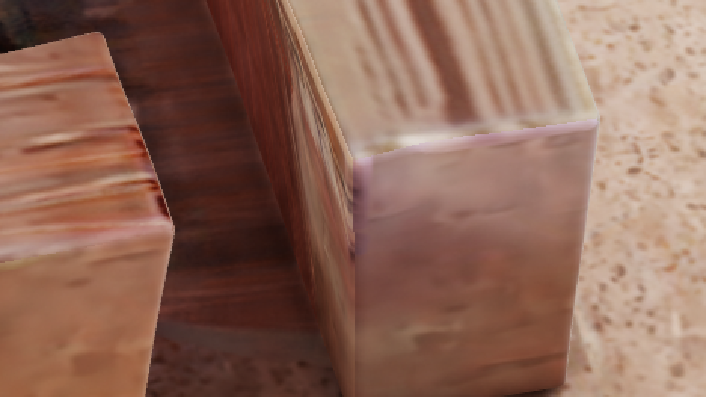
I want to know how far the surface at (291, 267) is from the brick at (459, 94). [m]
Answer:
0.14 m
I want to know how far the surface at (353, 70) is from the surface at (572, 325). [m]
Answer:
0.15 m
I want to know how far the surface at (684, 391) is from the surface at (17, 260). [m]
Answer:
0.24 m
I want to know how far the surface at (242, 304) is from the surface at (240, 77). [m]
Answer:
0.08 m
